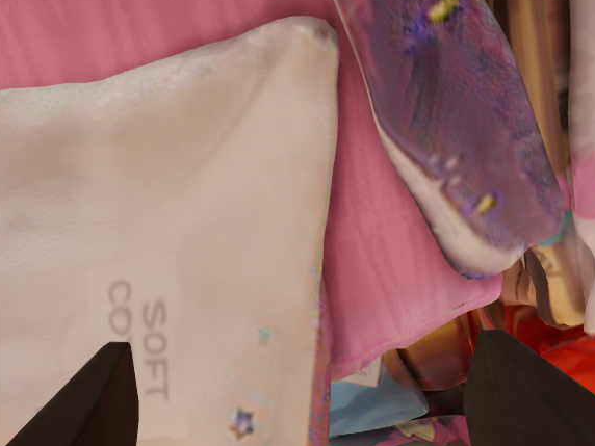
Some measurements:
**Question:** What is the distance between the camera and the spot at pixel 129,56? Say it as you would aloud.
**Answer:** one hundred seventy-two millimetres

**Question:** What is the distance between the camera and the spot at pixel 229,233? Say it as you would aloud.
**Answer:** one hundred seventy-eight millimetres

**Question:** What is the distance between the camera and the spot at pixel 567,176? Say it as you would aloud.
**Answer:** two hundred seventy-nine millimetres

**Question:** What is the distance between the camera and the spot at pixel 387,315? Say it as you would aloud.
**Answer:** two hundred one millimetres

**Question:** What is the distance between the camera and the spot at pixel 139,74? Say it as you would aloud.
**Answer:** one hundred seventy-one millimetres

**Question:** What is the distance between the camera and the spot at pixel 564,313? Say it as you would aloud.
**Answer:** two hundred ninety-three millimetres

